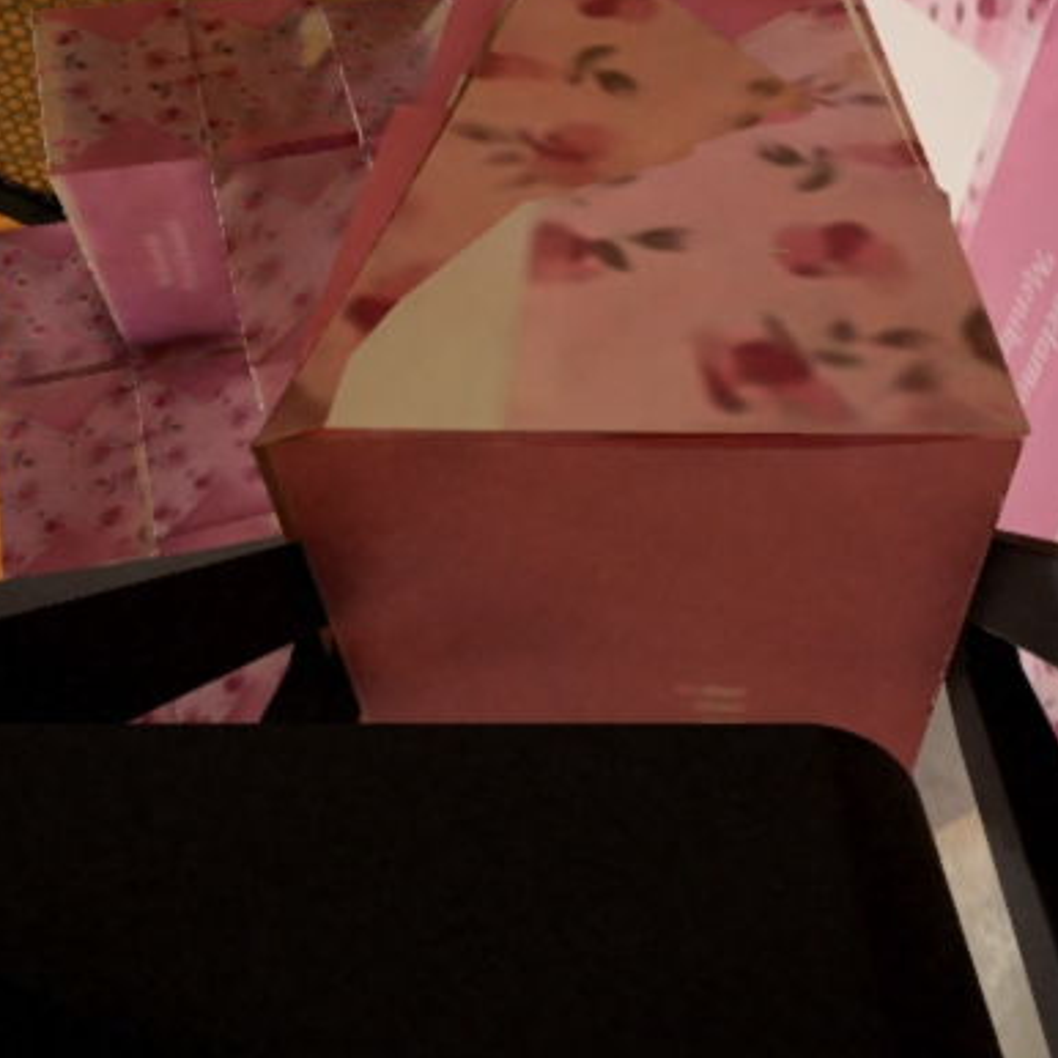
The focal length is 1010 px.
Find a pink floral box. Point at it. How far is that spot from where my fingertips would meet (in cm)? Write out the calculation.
Where the fingertips would meet: pixel (657, 570), depth: about 12.6 cm
Pink floral box: pixel (771, 368), depth: about 9.8 cm
Ahead = object depth - fingertip depth = 9.8 - 12.6 = -2.8 cm
Right of the fingertips: about 1.2 cm
Down from the fingertips: about -2.5 cm
Total distance = sqrt(ahead^2 + right^2 + down^2) = sqrt((-2.8)^2 + 1.2^2 + (-2.5)^2) = 3.9 cm
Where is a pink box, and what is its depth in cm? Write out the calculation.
Location: (116, 80)
Opposite edges: (106, 6), (159, 345)
Size in the image = sqrt((159 - 106)^2 + (345 - 6)^2) = 343 px
Real size: about 18.4 cm
Distance = focal length * real size / size in the image = 1010 * 18.4 / 343 = 54.2 cm
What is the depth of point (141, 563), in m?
0.084
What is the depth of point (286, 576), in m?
0.097
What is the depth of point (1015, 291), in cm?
28.0
